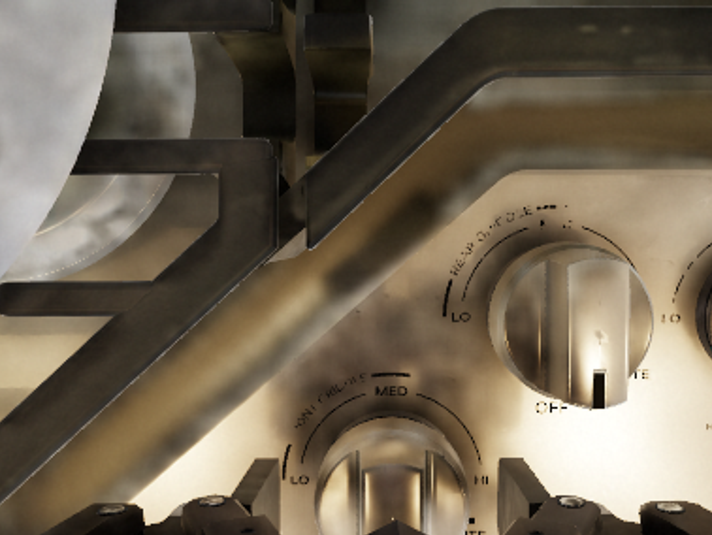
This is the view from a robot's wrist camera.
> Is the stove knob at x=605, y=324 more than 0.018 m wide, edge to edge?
yes
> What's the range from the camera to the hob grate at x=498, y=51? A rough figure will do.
The depth is 0.17 m.
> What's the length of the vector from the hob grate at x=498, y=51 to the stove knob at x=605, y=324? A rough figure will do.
It's about 0.07 m.
